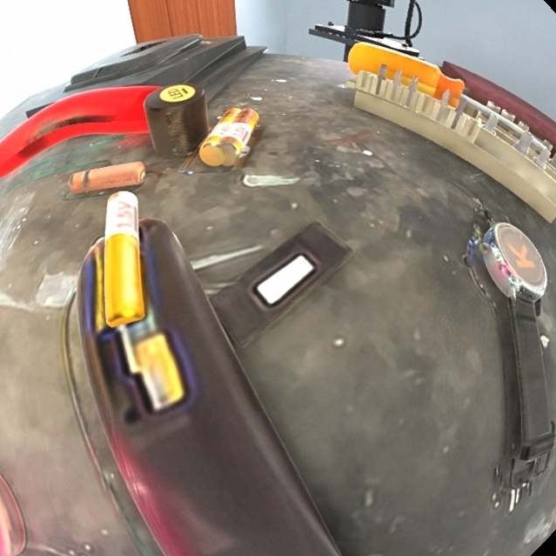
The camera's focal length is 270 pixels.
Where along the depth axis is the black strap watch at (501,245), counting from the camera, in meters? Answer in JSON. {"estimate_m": 0.090}
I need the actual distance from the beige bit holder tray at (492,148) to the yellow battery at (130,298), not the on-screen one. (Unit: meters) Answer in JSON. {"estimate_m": 0.211}
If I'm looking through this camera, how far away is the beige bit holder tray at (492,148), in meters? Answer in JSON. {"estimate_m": 0.123}
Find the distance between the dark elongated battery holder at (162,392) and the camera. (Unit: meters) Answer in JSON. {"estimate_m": 0.051}
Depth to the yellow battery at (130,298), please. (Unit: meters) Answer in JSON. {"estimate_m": 0.056}
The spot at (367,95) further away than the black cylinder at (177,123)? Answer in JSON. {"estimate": true}
